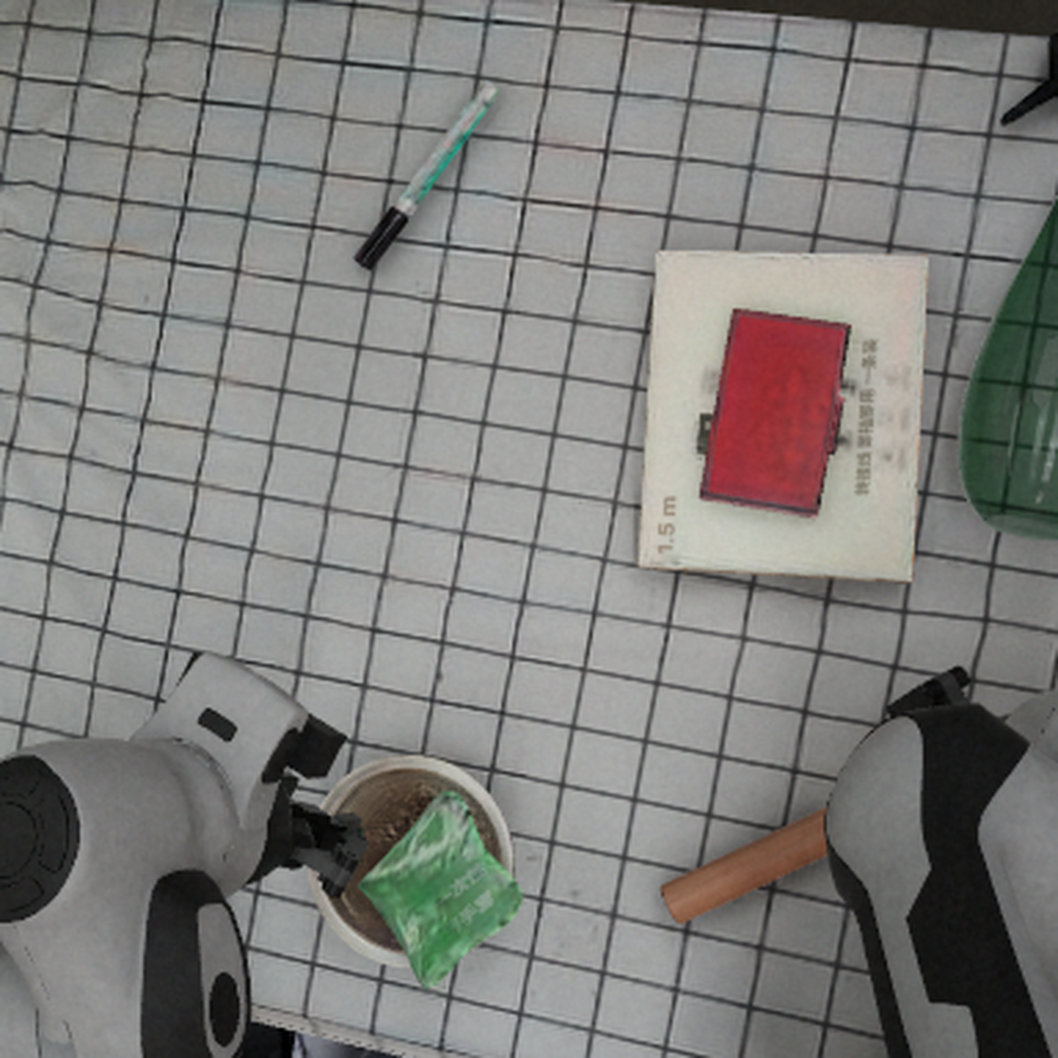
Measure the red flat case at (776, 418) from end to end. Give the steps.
Actual size ≈ 12.0 cm
Endpoints: (761, 509), (793, 317)
Size in pixels = √((793 - 761)² + (509 - 317)²) = 195 px
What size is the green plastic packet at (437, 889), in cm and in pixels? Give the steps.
Actual size ≈ 8.3 cm
Endpoints: (386, 922), (490, 855)
Size in pixels = √((490 - 386)² + (922 - 855)²) = 124 px
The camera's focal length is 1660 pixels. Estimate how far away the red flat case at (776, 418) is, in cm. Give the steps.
Distance from the camera = focal length × actual size / size in pixels = 1660 × 12.0 / 195 = 102.2 cm
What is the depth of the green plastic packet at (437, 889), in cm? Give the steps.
Distance from the camera = focal length × actual size / size in pixels = 1660 × 8.3 / 124 = 111.1 cm
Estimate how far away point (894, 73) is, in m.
1.072
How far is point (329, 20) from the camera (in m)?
1.155
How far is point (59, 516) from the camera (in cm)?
117.8
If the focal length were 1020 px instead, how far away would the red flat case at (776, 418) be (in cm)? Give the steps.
Distance from the camera = focal length × actual size / size in pixels = 1020 × 12.0 / 195 = 62.8 cm
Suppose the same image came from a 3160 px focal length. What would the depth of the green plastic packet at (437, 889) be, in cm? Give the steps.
Distance from the camera = focal length × actual size / size in pixels = 3160 × 8.3 / 124 = 211.5 cm
